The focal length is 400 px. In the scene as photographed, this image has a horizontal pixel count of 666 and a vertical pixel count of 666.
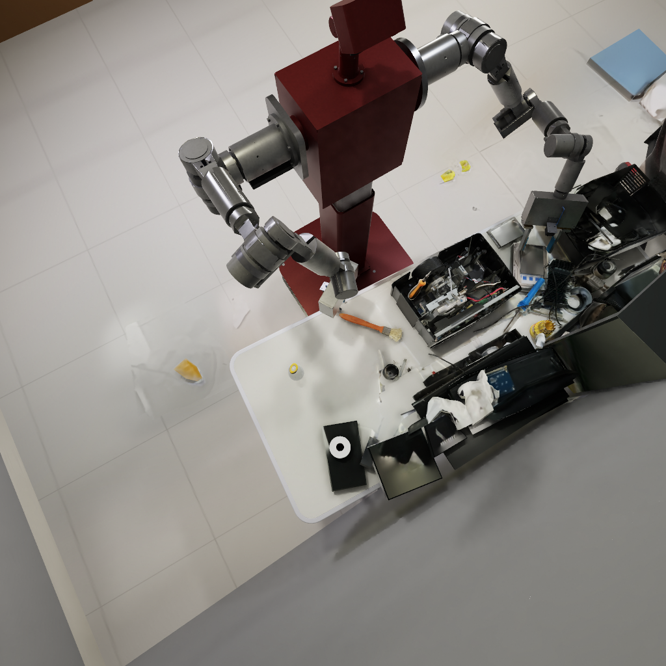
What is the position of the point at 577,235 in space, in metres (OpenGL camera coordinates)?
(0.781, 0.311, -1.283)

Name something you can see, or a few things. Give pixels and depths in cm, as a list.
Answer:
- white rag [480,402]: 104.3 cm

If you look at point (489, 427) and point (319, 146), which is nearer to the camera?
point (319, 146)

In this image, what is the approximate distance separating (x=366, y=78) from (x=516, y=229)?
2.368ft

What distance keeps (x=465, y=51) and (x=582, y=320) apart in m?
0.798

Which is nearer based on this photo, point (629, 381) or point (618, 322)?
point (618, 322)

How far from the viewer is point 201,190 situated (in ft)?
2.823

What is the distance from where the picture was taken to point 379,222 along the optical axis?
1.797m

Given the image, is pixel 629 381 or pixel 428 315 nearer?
pixel 629 381

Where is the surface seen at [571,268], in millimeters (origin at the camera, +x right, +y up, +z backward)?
(739, 201, -1244)

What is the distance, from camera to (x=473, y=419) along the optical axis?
3.424ft

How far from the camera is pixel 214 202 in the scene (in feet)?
2.483

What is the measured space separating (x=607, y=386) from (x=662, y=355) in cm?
21.6

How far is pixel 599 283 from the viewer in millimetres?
1192

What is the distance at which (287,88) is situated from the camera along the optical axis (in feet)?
2.757

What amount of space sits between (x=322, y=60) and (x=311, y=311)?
0.973 m

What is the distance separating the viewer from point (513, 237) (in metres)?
1.290

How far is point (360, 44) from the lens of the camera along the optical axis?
67.3 cm
